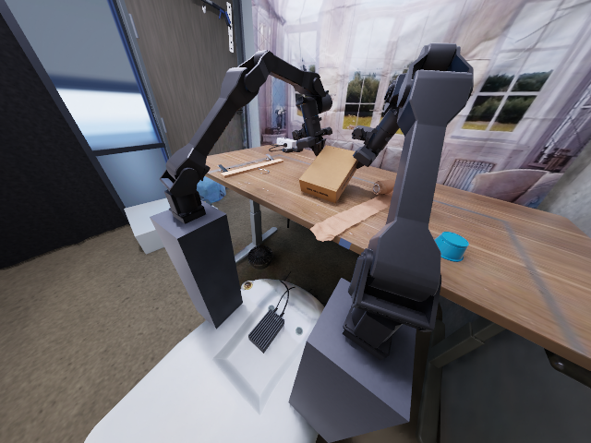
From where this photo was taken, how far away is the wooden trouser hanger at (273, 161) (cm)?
About 88.4 centimetres
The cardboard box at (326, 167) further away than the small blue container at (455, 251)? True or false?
True
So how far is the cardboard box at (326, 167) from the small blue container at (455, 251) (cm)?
About 43.6 centimetres
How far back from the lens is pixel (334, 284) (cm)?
About 132.7 centimetres
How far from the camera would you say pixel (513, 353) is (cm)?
About 62.2 centimetres
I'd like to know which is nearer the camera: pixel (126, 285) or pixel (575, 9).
Pixel (575, 9)
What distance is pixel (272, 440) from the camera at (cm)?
About 47.8 centimetres
